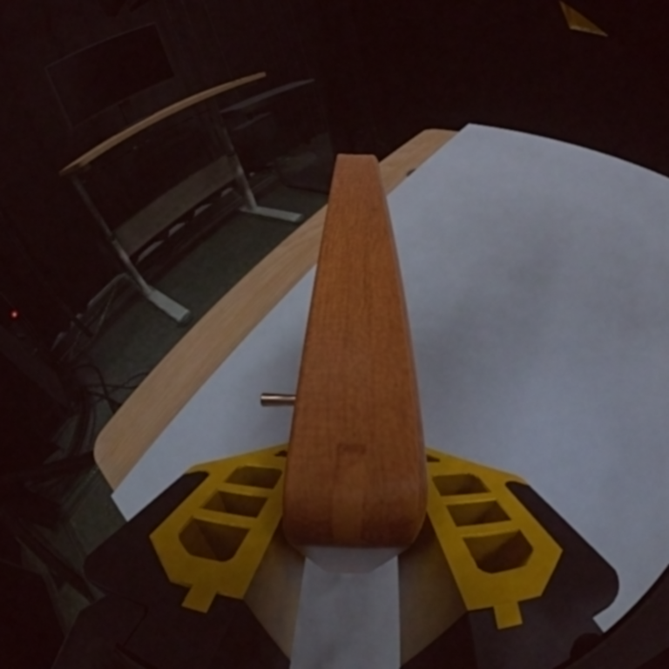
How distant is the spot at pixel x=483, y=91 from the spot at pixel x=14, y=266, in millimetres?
2359
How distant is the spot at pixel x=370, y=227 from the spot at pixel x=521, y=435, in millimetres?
161
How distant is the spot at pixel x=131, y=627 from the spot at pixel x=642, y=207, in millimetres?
566
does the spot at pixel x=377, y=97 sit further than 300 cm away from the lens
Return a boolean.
False
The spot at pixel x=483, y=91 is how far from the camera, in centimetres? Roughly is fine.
103
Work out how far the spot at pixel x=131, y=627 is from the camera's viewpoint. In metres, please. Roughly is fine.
0.02
